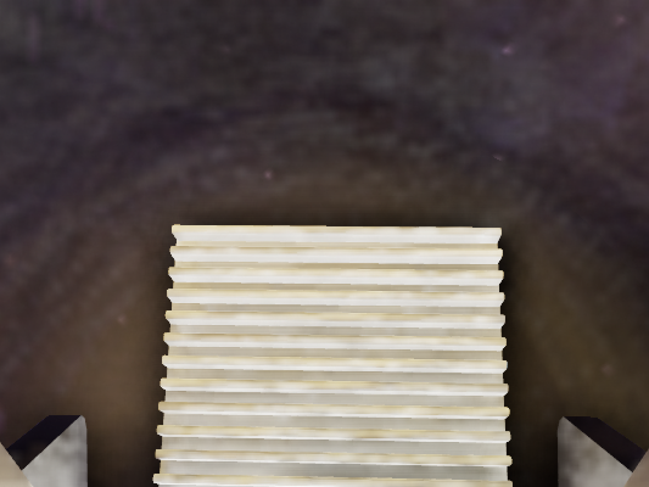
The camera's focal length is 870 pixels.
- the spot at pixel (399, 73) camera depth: 152 mm
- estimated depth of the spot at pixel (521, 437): 149 mm
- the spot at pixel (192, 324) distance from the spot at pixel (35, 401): 30 mm
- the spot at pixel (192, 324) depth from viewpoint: 150 mm
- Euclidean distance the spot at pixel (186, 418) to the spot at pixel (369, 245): 43 mm
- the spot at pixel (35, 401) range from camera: 150 mm
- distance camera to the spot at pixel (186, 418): 146 mm
